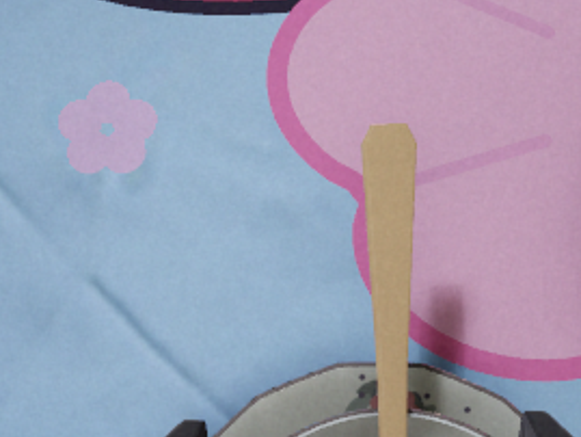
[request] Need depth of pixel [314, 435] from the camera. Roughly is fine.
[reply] 21 centimetres
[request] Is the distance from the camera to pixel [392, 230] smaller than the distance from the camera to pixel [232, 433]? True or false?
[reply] True
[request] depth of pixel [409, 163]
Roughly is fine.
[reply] 20 centimetres
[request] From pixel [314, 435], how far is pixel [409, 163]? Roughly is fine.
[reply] 7 centimetres
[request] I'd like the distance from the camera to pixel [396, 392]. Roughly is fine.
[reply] 20 centimetres
